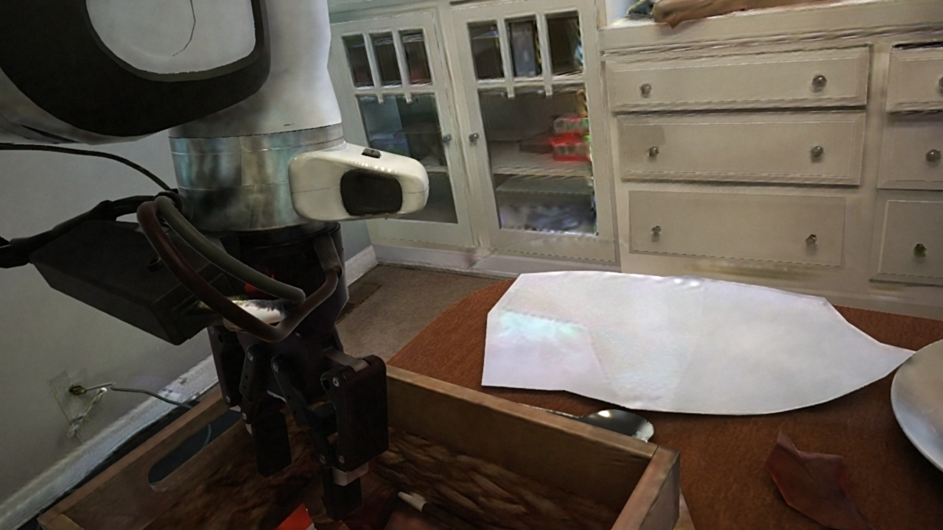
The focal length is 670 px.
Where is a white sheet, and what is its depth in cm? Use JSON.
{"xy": [545, 326], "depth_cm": 67.4}
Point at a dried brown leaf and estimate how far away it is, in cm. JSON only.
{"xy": [826, 497], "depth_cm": 43.1}
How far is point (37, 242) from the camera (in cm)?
35.2
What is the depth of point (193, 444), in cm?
193.4
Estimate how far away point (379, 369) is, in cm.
35.1
